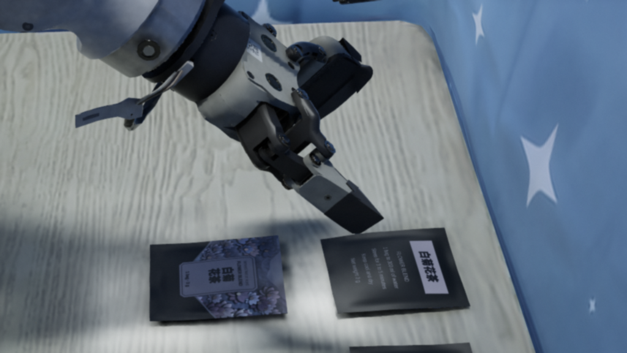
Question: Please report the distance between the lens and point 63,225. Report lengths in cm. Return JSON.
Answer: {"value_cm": 91.9}

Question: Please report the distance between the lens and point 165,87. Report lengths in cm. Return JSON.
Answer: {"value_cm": 70.5}

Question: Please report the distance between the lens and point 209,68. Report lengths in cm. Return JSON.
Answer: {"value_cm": 71.3}

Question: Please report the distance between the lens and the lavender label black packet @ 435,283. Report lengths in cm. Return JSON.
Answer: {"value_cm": 87.6}

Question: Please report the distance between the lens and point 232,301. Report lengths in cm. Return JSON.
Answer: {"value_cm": 85.4}

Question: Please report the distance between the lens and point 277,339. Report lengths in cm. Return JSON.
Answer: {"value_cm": 83.7}

